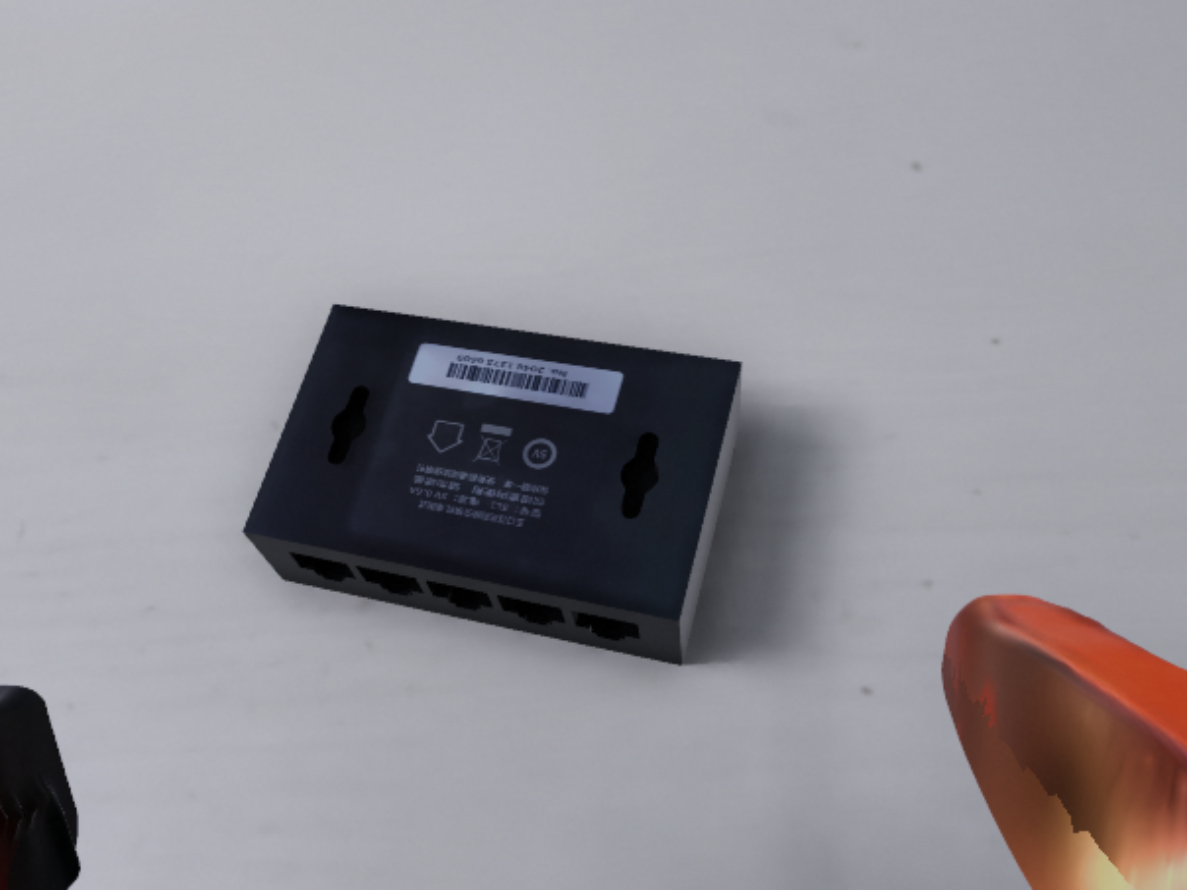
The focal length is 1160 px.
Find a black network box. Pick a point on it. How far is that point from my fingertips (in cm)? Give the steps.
Where the fingertips would meet: at (516, 705), depth ≈ 12.6 cm
Black network box: at (388, 421), depth ≈ 22.0 cm
Forward = object depth - fingertip depth = 22.0 - 12.6 = 9.4 cm
Right of the fingertips ≈ -2.2 cm
Down from the fingertips ≈ -4.2 cm
Total distance = √(forward² + right² + down²) = √(9.4² + (-2.2)² + (-4.2)²) = 10.5 cm
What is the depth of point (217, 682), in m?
0.229
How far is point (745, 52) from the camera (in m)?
0.272
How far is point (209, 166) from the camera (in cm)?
28.7
